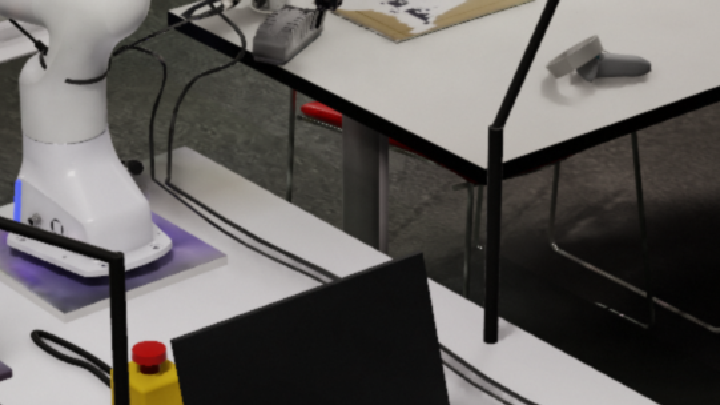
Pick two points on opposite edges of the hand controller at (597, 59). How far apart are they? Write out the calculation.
True size ≈ 6.5 cm
Endpoints: (595, 34), (599, 77)
Apparent size = sqrt((599 - 595)^2 + (77 - 34)^2) = 43 px
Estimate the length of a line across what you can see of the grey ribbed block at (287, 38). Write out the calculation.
True size ≈ 7.3 cm
Endpoints: (268, 16), (299, 52)
Apparent size = sqrt((299 - 268)^2 + (52 - 16)^2) = 48 px
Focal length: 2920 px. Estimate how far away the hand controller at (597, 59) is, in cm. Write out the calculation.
Depth = focal length * true size / apparent size = 2920 * 6.5 / 43 = 441.4 cm
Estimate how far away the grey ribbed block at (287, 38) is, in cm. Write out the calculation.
Depth = focal length * true size / apparent size = 2920 * 7.3 / 48 = 444.1 cm
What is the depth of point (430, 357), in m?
3.288
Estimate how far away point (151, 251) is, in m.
3.707
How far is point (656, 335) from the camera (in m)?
5.150
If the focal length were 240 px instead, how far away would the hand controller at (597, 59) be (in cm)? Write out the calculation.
Depth = focal length * true size / apparent size = 240 * 6.5 / 43 = 36.3 cm
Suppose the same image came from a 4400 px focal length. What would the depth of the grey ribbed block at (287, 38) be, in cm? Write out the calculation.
Depth = focal length * true size / apparent size = 4400 * 7.3 / 48 = 669.2 cm
